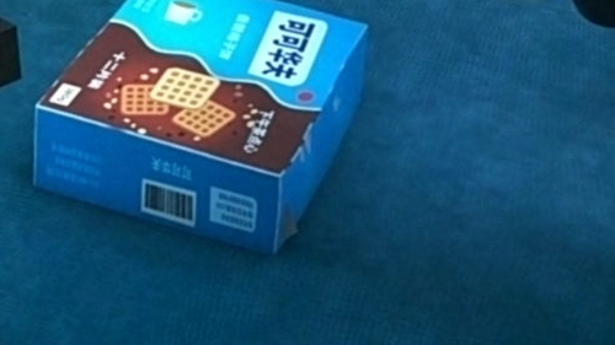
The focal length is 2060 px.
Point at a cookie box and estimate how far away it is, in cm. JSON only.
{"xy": [268, 120], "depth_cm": 110.8}
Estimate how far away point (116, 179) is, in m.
1.109
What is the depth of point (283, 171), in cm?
107.0
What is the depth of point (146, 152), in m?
1.093
